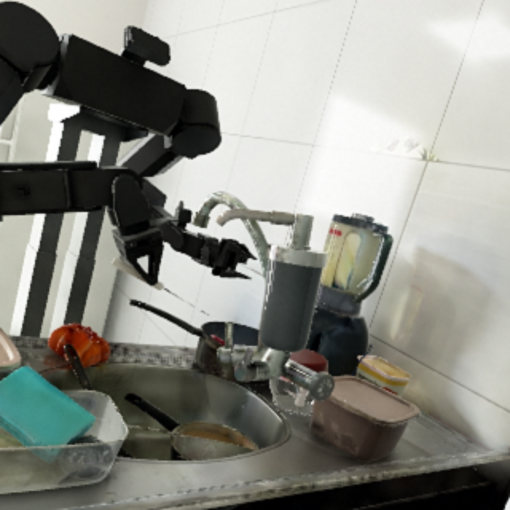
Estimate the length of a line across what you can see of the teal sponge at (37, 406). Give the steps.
Actual size ≈ 7.2 cm
Endpoints: (14, 437), (54, 386)
Size in pixels = √((54 − 14)² + (437 − 386)²) = 65 px
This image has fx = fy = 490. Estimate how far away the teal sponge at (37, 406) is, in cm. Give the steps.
Distance from the camera = focal length × actual size ÷ size in pixels = 490 × 7.2 ÷ 65 = 54.3 cm
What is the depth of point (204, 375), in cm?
99.6
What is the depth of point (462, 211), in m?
1.108
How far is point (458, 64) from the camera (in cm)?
116.7
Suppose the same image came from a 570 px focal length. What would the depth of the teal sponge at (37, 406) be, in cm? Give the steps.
Distance from the camera = focal length × actual size ÷ size in pixels = 570 × 7.2 ÷ 65 = 63.1 cm
